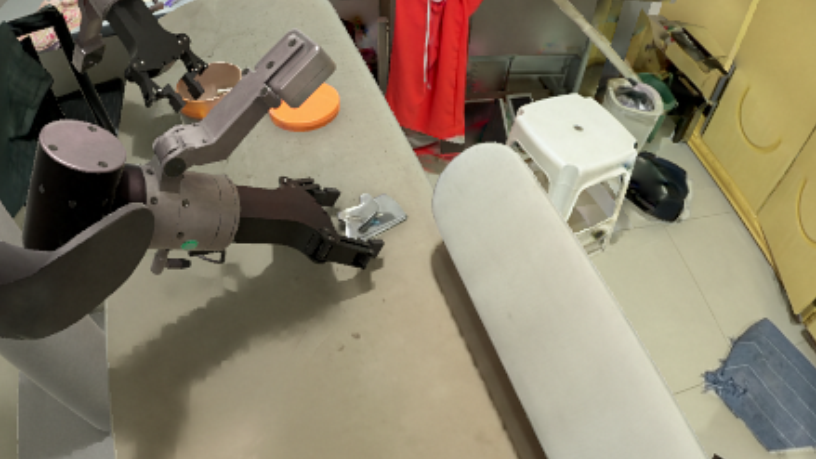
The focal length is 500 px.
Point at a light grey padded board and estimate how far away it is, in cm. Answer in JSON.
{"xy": [528, 290], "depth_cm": 35.1}
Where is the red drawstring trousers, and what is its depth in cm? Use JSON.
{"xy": [435, 26], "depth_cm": 129.2}
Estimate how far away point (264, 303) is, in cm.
42.9
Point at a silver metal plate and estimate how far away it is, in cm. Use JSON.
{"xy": [380, 212], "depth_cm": 50.1}
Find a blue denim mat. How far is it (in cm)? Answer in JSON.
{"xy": [776, 391], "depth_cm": 123.5}
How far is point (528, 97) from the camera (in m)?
1.920
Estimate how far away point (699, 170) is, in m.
1.890
